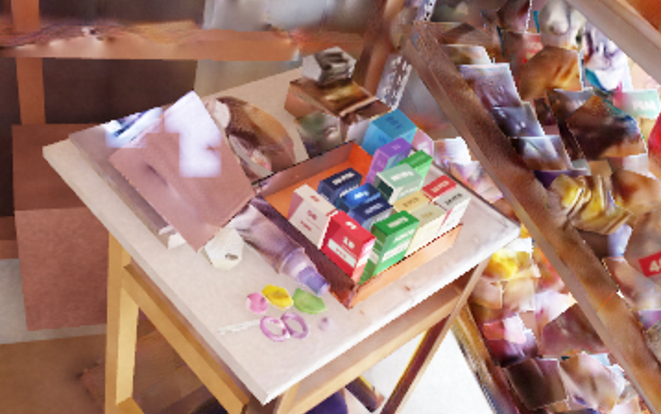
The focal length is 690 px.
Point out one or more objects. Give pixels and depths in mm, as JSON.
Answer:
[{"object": "book", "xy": [187, 198], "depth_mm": 829}]

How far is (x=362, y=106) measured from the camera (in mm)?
1056

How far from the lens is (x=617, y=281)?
3.513 feet

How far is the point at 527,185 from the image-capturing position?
3.893ft

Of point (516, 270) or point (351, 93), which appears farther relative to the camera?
point (516, 270)

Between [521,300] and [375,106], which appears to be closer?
[375,106]

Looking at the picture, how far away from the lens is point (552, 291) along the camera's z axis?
143.4 cm

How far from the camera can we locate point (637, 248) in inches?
42.42

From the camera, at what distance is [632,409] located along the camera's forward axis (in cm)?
132.3

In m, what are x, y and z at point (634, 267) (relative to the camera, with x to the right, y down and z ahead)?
(0.444, 0.090, 1.079)

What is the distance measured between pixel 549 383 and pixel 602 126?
17.90 inches

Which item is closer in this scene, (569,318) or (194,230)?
(194,230)

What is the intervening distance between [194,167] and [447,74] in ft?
2.325

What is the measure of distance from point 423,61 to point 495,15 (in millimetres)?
179

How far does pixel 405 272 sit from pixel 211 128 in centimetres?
32.8

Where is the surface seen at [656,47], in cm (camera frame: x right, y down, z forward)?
(43.3, -21.3, 100.1)

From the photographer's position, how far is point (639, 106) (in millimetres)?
1407

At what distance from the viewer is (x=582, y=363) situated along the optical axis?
1.290 m
